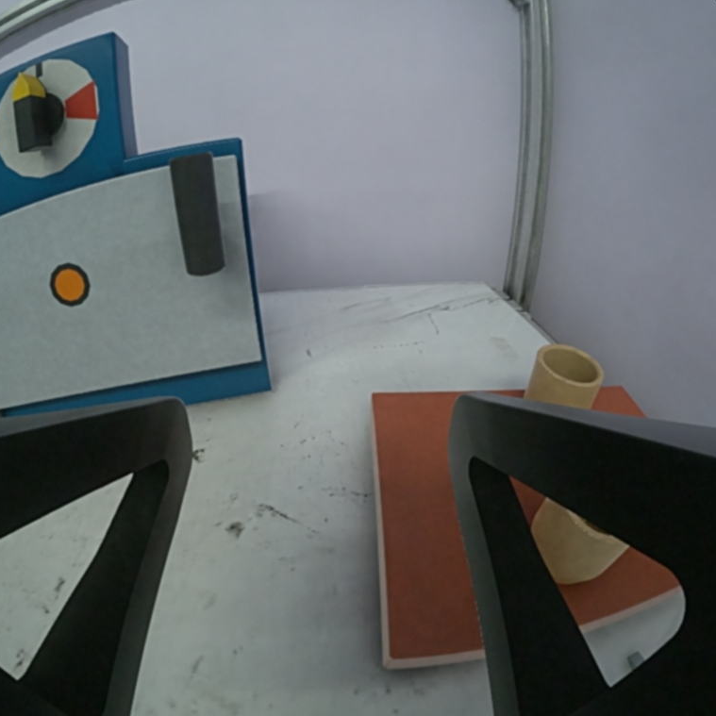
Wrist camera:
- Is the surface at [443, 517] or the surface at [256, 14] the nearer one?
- The surface at [443, 517].
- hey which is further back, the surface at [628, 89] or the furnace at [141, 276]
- The surface at [628, 89].
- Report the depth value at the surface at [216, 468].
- About 18.1 centimetres.
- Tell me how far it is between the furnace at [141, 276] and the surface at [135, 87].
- About 27.4 centimetres.
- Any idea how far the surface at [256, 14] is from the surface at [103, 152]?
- About 25.7 centimetres.
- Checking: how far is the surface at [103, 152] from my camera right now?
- About 12.9 centimetres.
